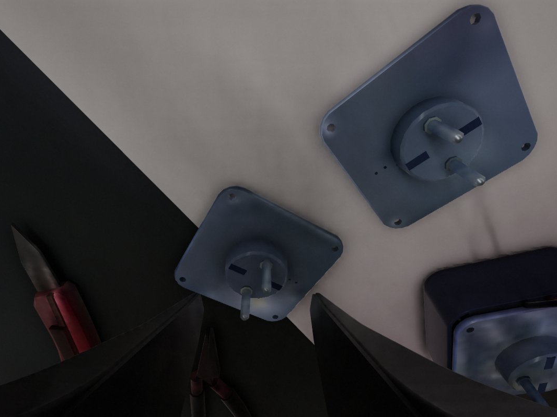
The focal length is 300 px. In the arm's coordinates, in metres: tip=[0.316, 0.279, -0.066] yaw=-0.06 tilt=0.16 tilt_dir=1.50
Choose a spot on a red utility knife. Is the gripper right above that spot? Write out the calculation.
Red utility knife: at (73, 319)
Spot straight below the gripper: (257, 268)
Error right in the image ≈ -0.095 m
Error up in the image ≈ -0.036 m
Image right, in the arm's axes = (cos(yaw), sin(yaw)) = (cos(-0.06), sin(-0.06)) = (0.998, -0.060)
Image up, in the arm's axes = (-sin(yaw), cos(yaw)) = (0.060, 0.998)
Move = error right · image right + error up · image up = -0.095 · (0.998, -0.060) + (-0.036) · (0.060, 0.998) = (-0.097, -0.030) m
Target = tip + move = (0.316, 0.279) + (-0.097, -0.030) = (0.219, 0.249) m
Distance to move = √((-0.097)² + (-0.030)²) = 0.102 m
Lined up (within 0.02 m)? 0.102 ≥ 0.02, so no
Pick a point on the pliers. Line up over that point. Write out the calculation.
Pliers: at (210, 353)
Spot straight below the gripper: (257, 268)
Error right in the image ≈ -0.028 m
Error up in the image ≈ -0.068 m
Image right, in the arm's axes = (cos(yaw), sin(yaw)) = (cos(-0.06), sin(-0.06)) = (0.998, -0.060)
Image up, in the arm's axes = (-sin(yaw), cos(yaw)) = (0.060, 0.998)
Move = error right · image right + error up · image up = -0.028 · (0.998, -0.060) + (-0.068) · (0.060, 0.998) = (-0.032, -0.066) m
Target = tip + move = (0.316, 0.279) + (-0.032, -0.066) = (0.284, 0.213) m
Distance to move = √((-0.032)² + (-0.066)²) = 0.073 m
Already lined up (within 0.02 m)? 0.073 ≥ 0.02, so no
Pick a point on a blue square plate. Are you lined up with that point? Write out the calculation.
Blue square plate: at (407, 115)
Spot straight below the gripper: (257, 268)
Error right in the image ≈ 0.055 m
Error up in the image ≈ 0.066 m
Image right, in the arm's axes = (cos(yaw), sin(yaw)) = (cos(-0.06), sin(-0.06)) = (0.998, -0.060)
Image up, in the arm's axes = (-sin(yaw), cos(yaw)) = (0.060, 0.998)
Move = error right · image right + error up · image up = 0.055 · (0.998, -0.060) + 0.066 · (0.060, 0.998) = (0.059, 0.063) m
Target = tip + move = (0.316, 0.279) + (0.059, 0.063) = (0.375, 0.342) m
Distance to move = √(0.059² + 0.063²) = 0.086 m
Lined up (within 0.02 m)? 0.086 ≥ 0.02, so no
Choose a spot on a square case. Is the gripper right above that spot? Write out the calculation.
Square case: at (453, 295)
Spot straight below the gripper: (257, 268)
Error right in the image ≈ 0.089 m
Error up in the image ≈ -0.011 m
Image right, in the arm's axes = (cos(yaw), sin(yaw)) = (cos(-0.06), sin(-0.06)) = (0.998, -0.060)
Image up, in the arm's axes = (-sin(yaw), cos(yaw)) = (0.060, 0.998)
Move = error right · image right + error up · image up = 0.089 · (0.998, -0.060) + (-0.011) · (0.060, 0.998) = (0.088, -0.016) m
Target = tip + move = (0.316, 0.279) + (0.088, -0.016) = (0.404, 0.263) m
Distance to move = √(0.088² + (-0.016)²) = 0.089 m
Lined up (within 0.02 m)? 0.089 ≥ 0.02, so no
